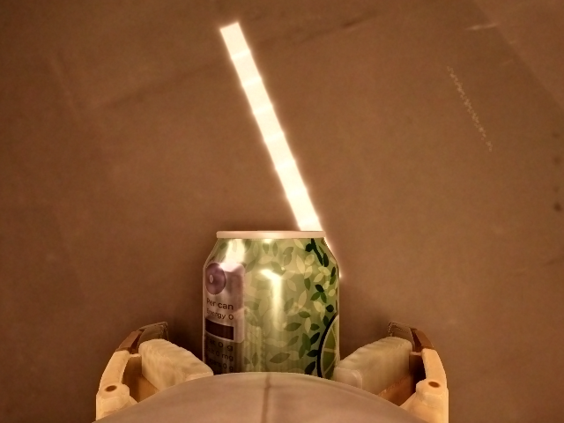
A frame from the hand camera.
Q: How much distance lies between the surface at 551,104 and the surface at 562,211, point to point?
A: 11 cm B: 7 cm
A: B: 7 cm
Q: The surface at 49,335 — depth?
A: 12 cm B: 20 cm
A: B: 20 cm
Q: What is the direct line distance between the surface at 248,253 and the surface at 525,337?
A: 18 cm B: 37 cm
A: A: 18 cm
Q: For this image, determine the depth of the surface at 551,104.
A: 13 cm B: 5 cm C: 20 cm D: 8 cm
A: C: 20 cm
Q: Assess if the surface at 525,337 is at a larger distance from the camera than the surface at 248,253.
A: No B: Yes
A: B: Yes
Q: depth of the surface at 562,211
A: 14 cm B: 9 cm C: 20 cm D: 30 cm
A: C: 20 cm
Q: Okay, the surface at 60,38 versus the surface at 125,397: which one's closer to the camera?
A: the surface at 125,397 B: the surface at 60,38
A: A: the surface at 125,397
